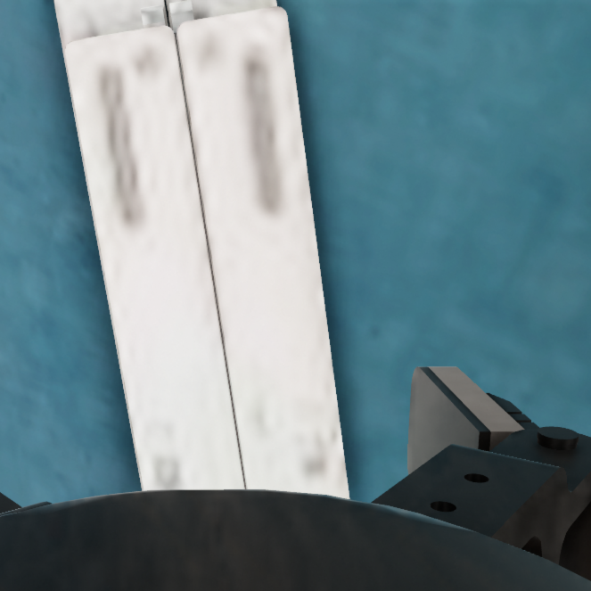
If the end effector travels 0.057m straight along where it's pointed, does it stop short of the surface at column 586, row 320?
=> Yes.
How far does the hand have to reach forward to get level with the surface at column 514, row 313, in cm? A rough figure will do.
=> About 12cm.
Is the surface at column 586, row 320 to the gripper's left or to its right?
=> Right.
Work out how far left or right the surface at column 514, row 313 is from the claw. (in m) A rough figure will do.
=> 0.10m to the right.
